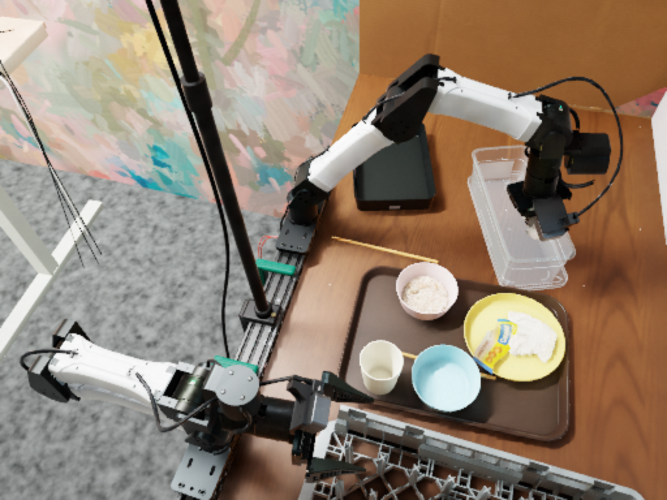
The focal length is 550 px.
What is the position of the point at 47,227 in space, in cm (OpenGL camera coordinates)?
(-117.9, 9.4, -226.5)

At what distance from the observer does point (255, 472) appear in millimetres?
922

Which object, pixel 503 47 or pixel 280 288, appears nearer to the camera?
pixel 280 288

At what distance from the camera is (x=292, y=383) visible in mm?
701

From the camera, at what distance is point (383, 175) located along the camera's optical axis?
132.8 cm

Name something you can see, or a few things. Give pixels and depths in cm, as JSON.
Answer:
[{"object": "blue bowl", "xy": [457, 379], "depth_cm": 99.8}, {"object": "small white cup", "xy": [375, 375], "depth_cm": 101.2}, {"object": "larger white tissue", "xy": [543, 337], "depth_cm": 103.1}, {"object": "yellow plate", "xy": [477, 324], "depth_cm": 106.9}, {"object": "grey dishwasher rack", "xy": [474, 460], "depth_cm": 86.7}, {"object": "pale pink bowl", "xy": [405, 274], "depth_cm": 110.5}]

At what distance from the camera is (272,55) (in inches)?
64.36

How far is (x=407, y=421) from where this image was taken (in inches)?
38.05

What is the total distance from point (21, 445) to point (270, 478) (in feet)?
3.969

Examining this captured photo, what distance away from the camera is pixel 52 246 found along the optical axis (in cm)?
220.1

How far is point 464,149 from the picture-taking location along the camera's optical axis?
138.0 centimetres

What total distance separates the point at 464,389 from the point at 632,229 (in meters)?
0.562

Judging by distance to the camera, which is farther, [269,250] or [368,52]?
[269,250]

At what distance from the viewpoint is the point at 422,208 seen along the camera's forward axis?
125.6 centimetres

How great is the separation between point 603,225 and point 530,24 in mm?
517

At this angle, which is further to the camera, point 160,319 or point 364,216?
point 160,319

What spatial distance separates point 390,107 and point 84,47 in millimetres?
1394

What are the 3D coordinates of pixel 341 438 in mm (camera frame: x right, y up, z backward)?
(15, -326, -952)
